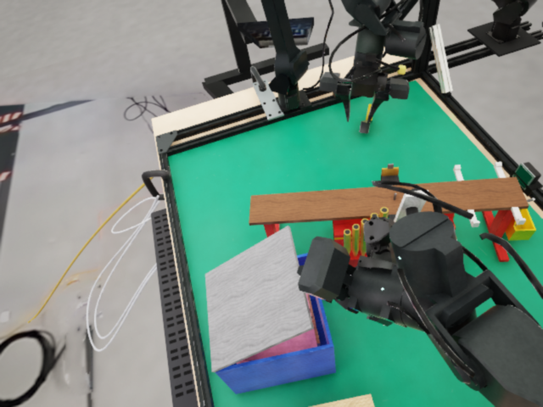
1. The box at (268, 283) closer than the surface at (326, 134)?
yes
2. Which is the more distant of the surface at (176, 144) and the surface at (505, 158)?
the surface at (176, 144)
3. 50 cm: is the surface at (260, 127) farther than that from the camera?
yes
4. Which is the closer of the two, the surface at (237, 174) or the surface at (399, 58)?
the surface at (237, 174)
